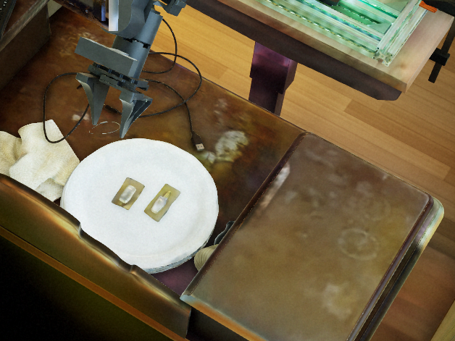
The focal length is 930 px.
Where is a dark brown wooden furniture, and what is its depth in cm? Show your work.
Location: (352, 235)
Opposite edges: (237, 217), (375, 303)
Span in the image = √((375 - 237)² + (303 - 217)²) = 163 px
True span ≈ 24.5 cm
Depth = focal length · true span / span in the image = 930 · 24.5 / 163 = 139.8 cm
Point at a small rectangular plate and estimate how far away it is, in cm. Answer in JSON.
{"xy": [135, 187], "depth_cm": 157.6}
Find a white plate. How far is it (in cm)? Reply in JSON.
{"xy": [94, 203], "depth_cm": 155.7}
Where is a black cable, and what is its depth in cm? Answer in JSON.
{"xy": [198, 141], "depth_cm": 165.3}
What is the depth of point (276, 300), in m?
1.366
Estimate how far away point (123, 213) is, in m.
1.550
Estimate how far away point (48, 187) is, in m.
1.583
